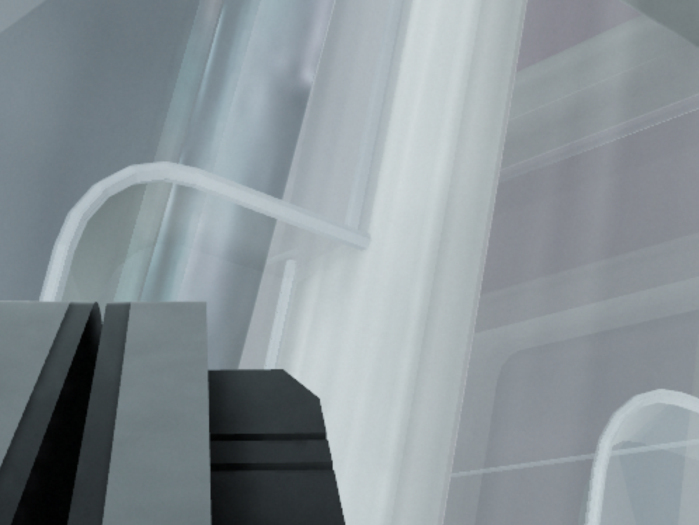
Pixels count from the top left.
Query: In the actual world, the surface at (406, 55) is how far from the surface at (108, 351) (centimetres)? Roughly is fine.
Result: 7 cm
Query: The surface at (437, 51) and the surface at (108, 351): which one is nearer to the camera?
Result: the surface at (108, 351)
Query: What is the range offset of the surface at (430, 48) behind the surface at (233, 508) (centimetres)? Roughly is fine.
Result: 7 cm
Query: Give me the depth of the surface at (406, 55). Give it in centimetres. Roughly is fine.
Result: 15 cm
